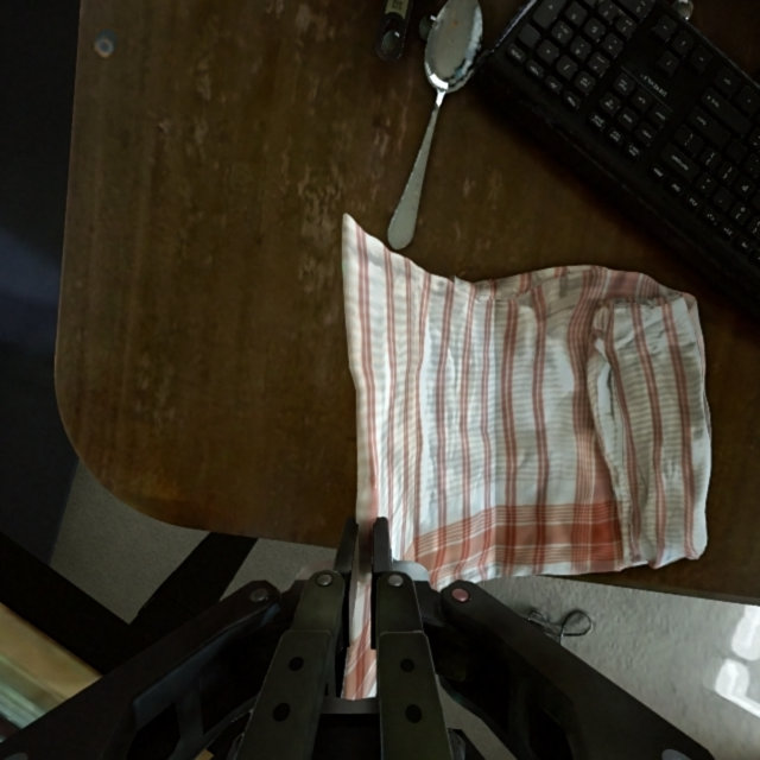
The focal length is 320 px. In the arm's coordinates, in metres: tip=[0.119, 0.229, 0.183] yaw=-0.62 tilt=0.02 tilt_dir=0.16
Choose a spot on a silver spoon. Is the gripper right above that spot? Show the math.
Silver spoon: pixel (443, 62)
Where the gripper would land: (371, 442)
Offset right in the picture ≈ 0.063 m
Offset up in the picture ≈ 0.330 m
Picture right, in the arm's axes = (cos(yaw), sin(yaw)) = (cos(-0.62), sin(-0.62)) = (0.814, -0.581)
Picture up, in the arm's axes = (-sin(yaw), cos(yaw)) = (0.581, 0.814)
Move = offset right * picture right + offset up * picture up = 0.063 * (0.814, -0.581) + 0.330 * (0.581, 0.814) = (0.243, 0.232) m
Goal = tip + move = (0.119, 0.229) + (0.243, 0.232) = (0.362, 0.461) m
Length of the move = sqrt(0.243^2 + 0.232^2) = 0.336 m
Lined up (within 0.02 m)? 0.336 >= 0.02, so no
